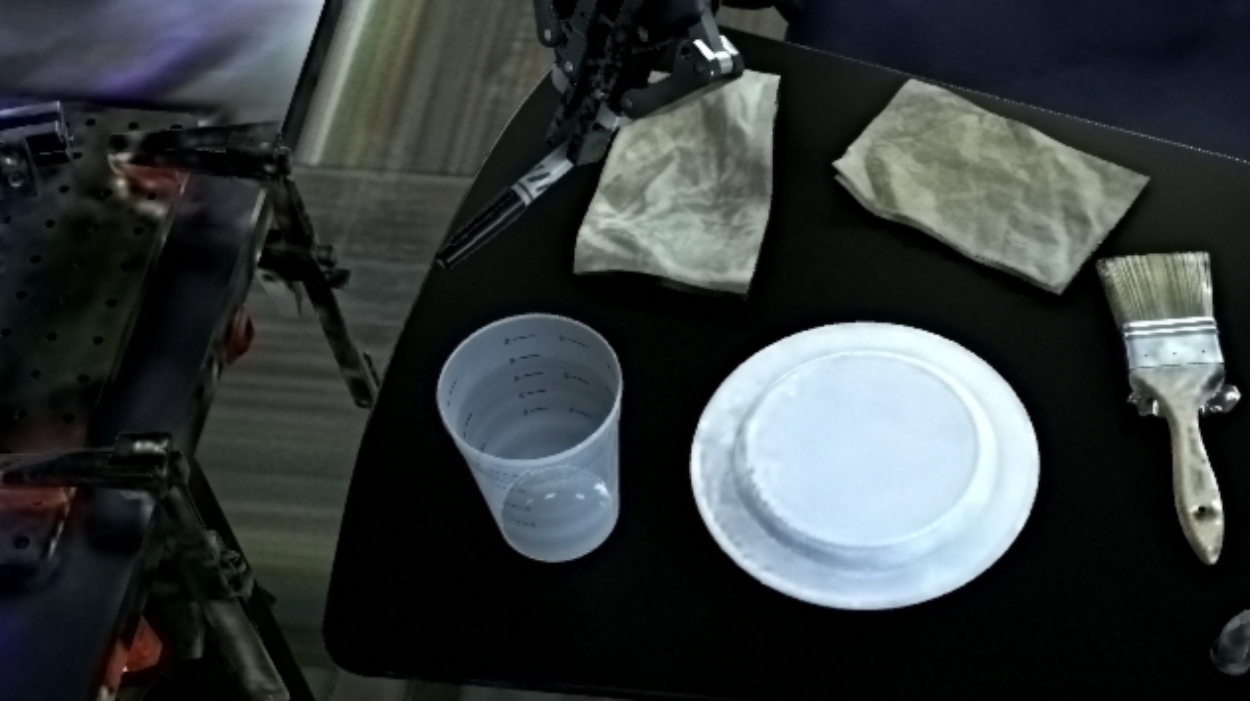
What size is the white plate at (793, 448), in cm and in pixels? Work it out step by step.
Real size ≈ 19.0 cm
Opposite edges: (691, 466), (1040, 466)
Apparent size = 1040 − 691 = 349 px
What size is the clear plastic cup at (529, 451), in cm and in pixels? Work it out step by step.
Real size ≈ 13.2 cm
Opposite edges: (529, 315), (529, 557)
Apparent size = 557 − 315 = 242 px
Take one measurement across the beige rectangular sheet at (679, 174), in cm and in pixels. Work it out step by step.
Real size ≈ 10.5 cm
Opposite edges: (606, 162), (772, 190)
Apparent size = √((772 − 606)² + (190 − 162)²) = 168 px
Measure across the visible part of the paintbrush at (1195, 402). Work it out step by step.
Real size ≈ 5.8 cm
Opposite edges: (1140, 415), (1240, 392)
Apparent size = √((1240 − 1140)² + (415 − 392)²) = 103 px
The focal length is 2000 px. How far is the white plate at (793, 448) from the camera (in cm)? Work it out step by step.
Depth = focal length × real size ÷ apparent size = 2000 × 19.0 ÷ 349 = 108.9 cm
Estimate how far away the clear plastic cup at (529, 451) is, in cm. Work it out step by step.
Depth = focal length × real size ÷ apparent size = 2000 × 13.2 ÷ 242 = 109.1 cm
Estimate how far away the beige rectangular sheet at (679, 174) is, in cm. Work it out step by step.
Depth = focal length × real size ÷ apparent size = 2000 × 10.5 ÷ 168 = 125.0 cm
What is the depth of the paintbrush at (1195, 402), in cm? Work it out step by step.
Depth = focal length × real size ÷ apparent size = 2000 × 5.8 ÷ 103 = 112.6 cm
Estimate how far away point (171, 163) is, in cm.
109.6
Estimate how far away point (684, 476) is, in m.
1.100
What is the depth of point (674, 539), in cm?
107.9
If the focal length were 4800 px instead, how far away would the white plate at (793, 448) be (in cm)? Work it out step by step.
Depth = focal length × real size ÷ apparent size = 4800 × 19.0 ÷ 349 = 261.3 cm
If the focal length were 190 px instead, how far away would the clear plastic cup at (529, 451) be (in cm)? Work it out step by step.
Depth = focal length × real size ÷ apparent size = 190 × 13.2 ÷ 242 = 10.4 cm
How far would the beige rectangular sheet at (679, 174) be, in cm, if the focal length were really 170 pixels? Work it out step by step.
Depth = focal length × real size ÷ apparent size = 170 × 10.5 ÷ 168 = 10.6 cm
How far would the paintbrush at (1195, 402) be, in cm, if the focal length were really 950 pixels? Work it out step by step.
Depth = focal length × real size ÷ apparent size = 950 × 5.8 ÷ 103 = 53.5 cm
